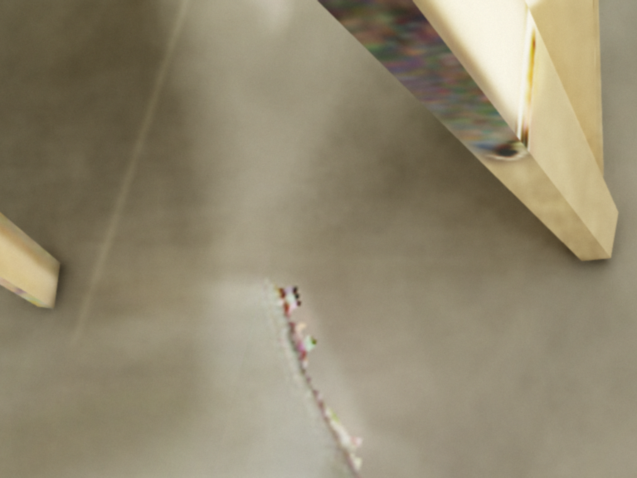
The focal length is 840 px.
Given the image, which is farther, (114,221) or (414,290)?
(114,221)

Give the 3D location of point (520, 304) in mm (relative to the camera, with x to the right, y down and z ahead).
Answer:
(126, 41, 522)

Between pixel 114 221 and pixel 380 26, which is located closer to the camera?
pixel 380 26

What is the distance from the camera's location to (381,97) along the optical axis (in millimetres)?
604

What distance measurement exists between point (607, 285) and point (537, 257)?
4.6cm

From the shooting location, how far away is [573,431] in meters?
0.49

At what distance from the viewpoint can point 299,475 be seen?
20.55 inches

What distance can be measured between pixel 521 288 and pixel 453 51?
298 millimetres

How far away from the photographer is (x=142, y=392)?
0.57 meters

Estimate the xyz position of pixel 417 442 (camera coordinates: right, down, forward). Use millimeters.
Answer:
(60, 124, 509)

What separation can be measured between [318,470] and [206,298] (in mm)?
144

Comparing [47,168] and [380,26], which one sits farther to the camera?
[47,168]

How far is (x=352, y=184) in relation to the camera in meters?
0.58

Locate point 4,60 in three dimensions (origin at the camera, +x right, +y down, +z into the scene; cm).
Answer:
(-26.9, -15.3, 72.1)

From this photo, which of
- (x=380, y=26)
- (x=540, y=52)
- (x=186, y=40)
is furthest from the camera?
(x=186, y=40)

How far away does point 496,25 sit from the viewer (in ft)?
0.93

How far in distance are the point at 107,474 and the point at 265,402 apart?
118 mm

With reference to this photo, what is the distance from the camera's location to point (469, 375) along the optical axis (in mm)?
515

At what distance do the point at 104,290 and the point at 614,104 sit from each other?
37.7 cm

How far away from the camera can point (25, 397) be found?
1.956 feet

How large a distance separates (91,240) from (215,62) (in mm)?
167

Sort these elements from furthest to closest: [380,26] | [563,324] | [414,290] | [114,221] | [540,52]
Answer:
[114,221] > [414,290] > [563,324] > [540,52] > [380,26]

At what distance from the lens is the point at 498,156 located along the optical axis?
13.45 inches
